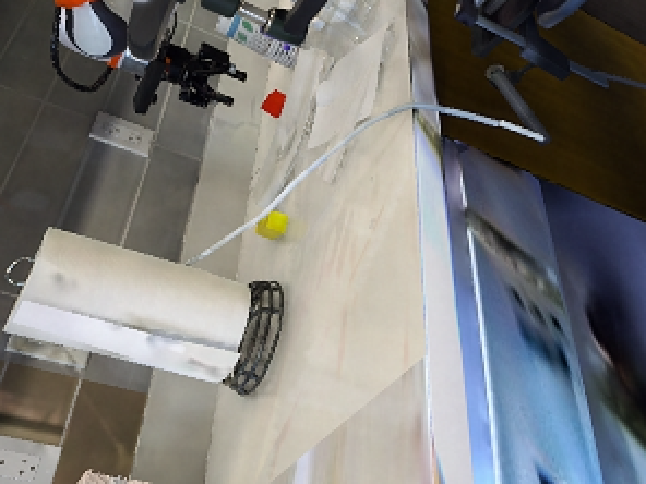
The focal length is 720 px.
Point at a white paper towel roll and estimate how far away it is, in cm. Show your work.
Location: (186, 325)
Edges: (26, 279), (244, 332)
Size in pixels = √((244 − 26)² + (332 − 279)²) = 224 px
Real size ≈ 28.0 cm
Distance = focal length × real size ÷ size in pixels = 720 × 28.0 ÷ 224 = 90.0 cm
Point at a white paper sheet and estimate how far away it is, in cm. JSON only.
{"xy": [326, 127], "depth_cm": 114.8}
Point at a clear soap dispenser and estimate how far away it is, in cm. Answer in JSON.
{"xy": [341, 9], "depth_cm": 111.5}
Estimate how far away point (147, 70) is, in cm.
129.6
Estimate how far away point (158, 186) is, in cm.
137.4
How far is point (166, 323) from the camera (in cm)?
93.6
